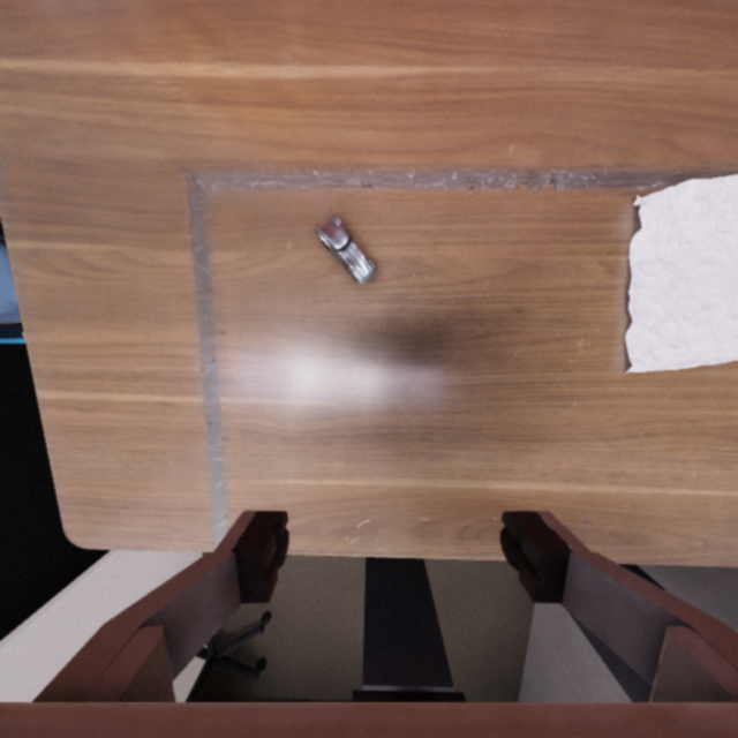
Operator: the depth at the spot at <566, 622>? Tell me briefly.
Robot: Close to 113.8 cm.
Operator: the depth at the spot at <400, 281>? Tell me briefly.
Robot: Close to 25.2 cm.
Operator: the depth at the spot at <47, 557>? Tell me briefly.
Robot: Close to 103.5 cm.
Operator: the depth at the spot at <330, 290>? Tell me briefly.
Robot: Close to 25.4 cm.
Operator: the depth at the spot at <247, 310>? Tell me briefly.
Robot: Close to 25.8 cm.
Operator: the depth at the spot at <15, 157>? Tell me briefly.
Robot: Close to 23.7 cm.
